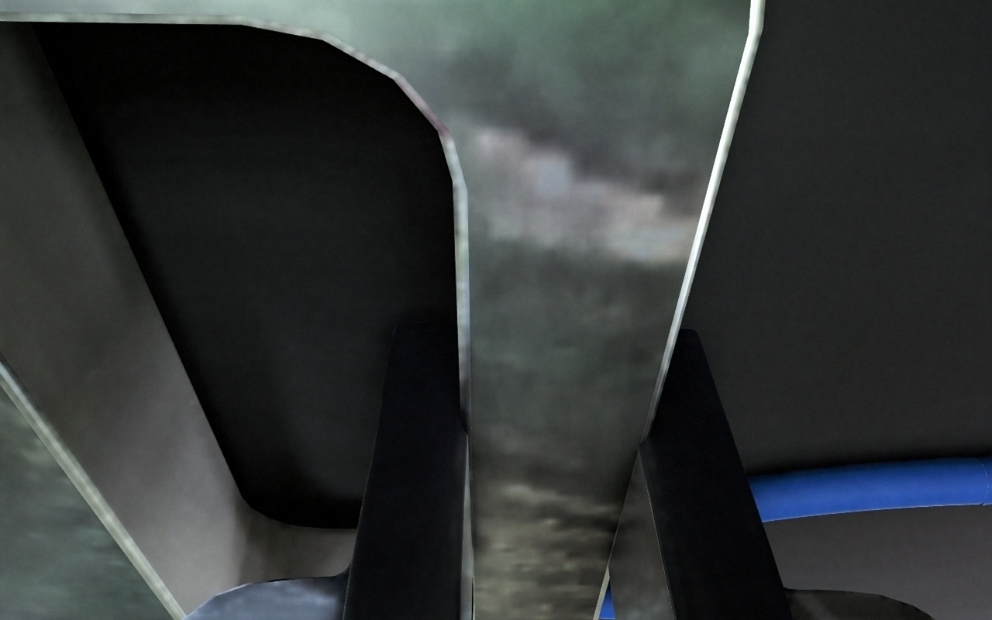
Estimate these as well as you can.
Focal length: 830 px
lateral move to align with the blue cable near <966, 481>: 0.06 metres right.
